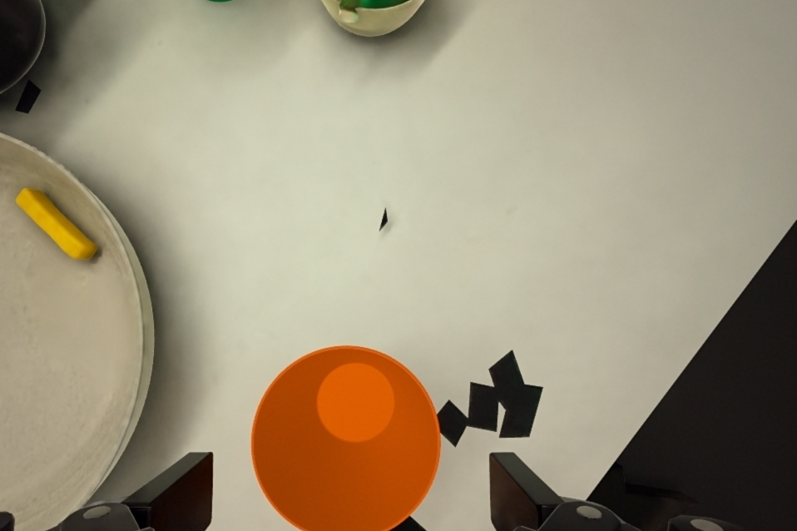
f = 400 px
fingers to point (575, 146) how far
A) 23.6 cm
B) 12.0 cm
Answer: A
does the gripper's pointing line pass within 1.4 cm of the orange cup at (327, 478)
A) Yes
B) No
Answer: B
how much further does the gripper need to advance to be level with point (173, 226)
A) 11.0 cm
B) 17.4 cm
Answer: A
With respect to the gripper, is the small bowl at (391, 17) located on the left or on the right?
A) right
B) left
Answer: A
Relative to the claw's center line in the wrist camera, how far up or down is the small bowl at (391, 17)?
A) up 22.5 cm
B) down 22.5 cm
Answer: A
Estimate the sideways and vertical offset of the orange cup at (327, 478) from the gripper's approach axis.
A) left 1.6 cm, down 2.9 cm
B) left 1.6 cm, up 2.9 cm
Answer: A
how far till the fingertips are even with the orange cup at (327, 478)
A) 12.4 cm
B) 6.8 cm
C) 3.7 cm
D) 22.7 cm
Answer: B
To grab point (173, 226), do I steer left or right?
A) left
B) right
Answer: A
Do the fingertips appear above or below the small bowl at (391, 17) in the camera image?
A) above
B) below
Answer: B
